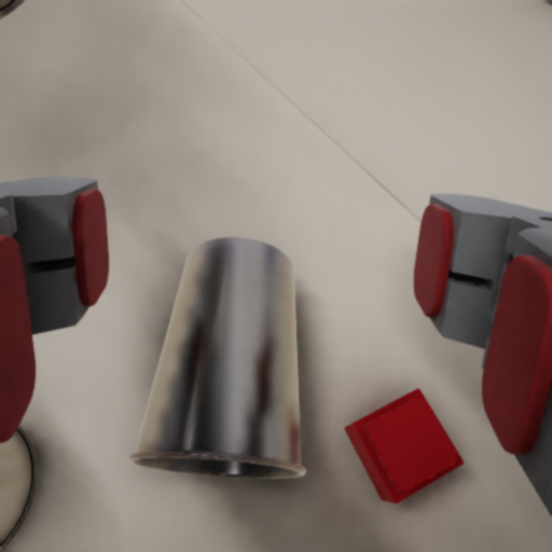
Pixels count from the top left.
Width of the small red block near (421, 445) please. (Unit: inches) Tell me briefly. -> The breadth of the small red block near (421, 445) is about 1.4 in.
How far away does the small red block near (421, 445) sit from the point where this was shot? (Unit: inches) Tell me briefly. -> The distance between the lens and the small red block near (421, 445) is 6.6 in.
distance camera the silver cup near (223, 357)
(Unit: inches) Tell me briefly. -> The silver cup near (223, 357) appears at a camera distance of 5.8 in.
